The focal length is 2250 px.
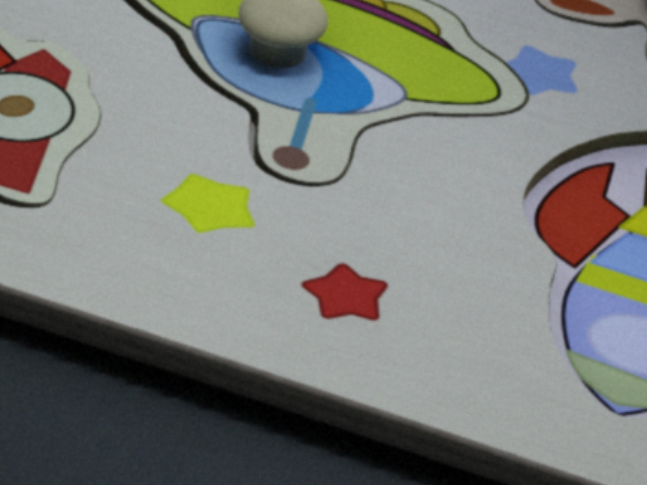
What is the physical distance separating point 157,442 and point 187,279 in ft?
0.080

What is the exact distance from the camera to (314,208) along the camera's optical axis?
321 mm

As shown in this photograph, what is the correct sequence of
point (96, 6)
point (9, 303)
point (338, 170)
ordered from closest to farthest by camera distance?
point (9, 303), point (338, 170), point (96, 6)

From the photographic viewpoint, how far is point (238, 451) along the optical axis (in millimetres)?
295

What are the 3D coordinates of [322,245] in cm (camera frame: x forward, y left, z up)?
(31.4, 0.0, 0.0)

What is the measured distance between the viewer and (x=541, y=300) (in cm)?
31.2

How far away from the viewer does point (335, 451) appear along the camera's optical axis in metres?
0.297

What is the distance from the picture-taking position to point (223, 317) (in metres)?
0.300

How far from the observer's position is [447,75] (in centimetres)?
35.1

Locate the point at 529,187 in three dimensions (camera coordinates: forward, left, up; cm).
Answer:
(33.3, -3.0, 0.8)

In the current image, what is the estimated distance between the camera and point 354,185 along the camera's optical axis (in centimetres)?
32.6

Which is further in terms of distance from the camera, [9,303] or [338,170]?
[338,170]

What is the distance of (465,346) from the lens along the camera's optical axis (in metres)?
0.303

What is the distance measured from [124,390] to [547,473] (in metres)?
0.058

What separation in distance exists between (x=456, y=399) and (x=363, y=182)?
45 mm

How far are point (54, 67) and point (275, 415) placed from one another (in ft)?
0.231

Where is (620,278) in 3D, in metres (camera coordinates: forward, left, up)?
(0.323, -0.043, -0.005)

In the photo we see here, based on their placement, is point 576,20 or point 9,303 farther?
point 576,20

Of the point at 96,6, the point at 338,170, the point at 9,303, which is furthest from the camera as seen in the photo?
the point at 96,6

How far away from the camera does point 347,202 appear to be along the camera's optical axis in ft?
1.059

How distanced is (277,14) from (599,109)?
5.2cm

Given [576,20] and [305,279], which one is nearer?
[305,279]
